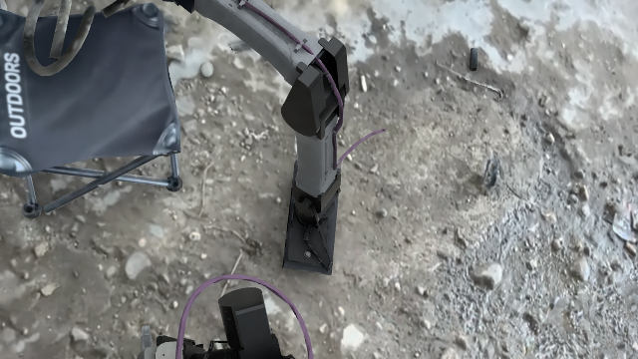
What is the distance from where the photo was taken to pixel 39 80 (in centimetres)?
105.8

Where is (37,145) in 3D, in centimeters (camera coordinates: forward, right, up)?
(100.8, -45.0, 5.5)

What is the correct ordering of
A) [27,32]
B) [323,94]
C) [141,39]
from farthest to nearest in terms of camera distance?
[141,39]
[27,32]
[323,94]

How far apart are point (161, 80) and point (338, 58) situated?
1.252 ft

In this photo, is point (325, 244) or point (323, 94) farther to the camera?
point (325, 244)

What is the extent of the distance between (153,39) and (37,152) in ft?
0.921

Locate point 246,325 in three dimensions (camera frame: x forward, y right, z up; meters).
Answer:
(0.757, -0.087, -0.175)

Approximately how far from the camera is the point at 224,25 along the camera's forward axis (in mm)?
881

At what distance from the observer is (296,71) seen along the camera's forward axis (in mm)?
851

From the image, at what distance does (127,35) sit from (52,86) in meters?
0.156

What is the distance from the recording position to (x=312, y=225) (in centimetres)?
123.8

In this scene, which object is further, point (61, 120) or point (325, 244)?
point (325, 244)

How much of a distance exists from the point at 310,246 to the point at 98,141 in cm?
43.5

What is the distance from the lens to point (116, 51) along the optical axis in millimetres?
1110

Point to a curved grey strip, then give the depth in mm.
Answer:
(57,68), 1013 mm

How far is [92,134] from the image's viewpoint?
1045 millimetres

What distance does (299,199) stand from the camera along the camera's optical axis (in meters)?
1.136

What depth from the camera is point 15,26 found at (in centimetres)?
105.9
